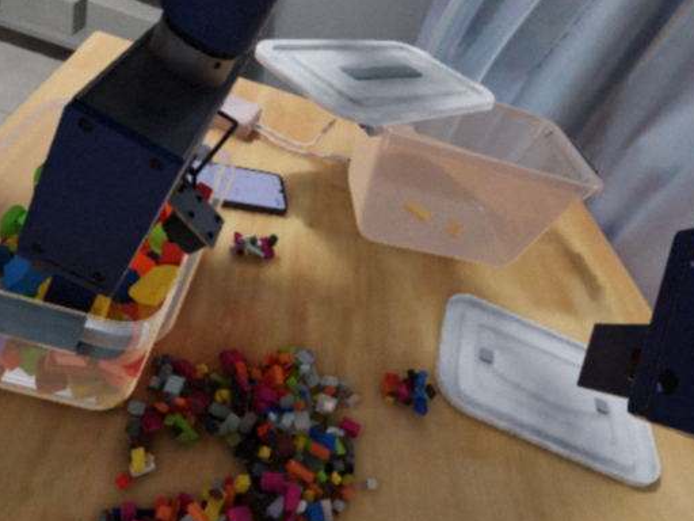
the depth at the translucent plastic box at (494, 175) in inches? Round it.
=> approximately 26 inches
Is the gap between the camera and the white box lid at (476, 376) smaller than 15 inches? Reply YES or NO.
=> NO
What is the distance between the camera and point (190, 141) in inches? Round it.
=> approximately 9 inches
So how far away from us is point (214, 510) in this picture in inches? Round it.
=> approximately 15 inches
